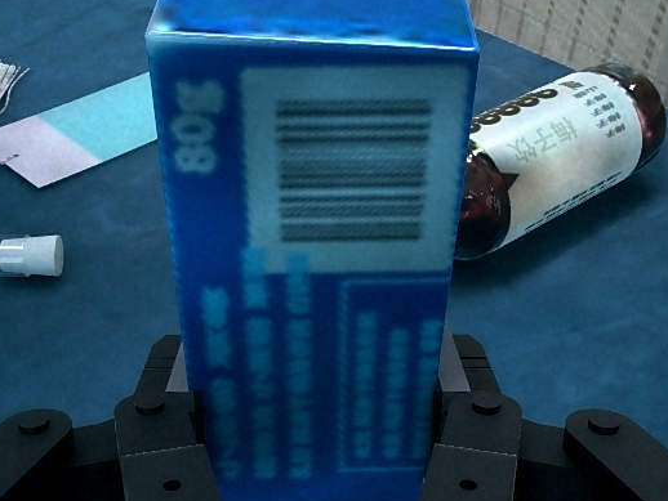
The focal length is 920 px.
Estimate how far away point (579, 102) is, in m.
0.472
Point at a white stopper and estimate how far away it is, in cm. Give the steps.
Position in the image: (47, 262)
Opposite edges: (23, 255), (63, 255)
Size in the image = 63 - 23 = 40 px
Actual size ≈ 1.9 cm
Distance = focal length * actual size / size in the image = 920 * 1.9 / 40 = 43.7 cm
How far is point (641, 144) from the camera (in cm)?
48.8
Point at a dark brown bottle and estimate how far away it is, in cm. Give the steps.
Position in the image: (551, 157)
Opposite edges: (515, 99), (573, 205)
Size in the image = sqrt((573 - 515)^2 + (205 - 99)^2) = 121 px
Actual size ≈ 6.2 cm
Distance = focal length * actual size / size in the image = 920 * 6.2 / 121 = 47.1 cm
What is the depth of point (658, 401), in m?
0.401
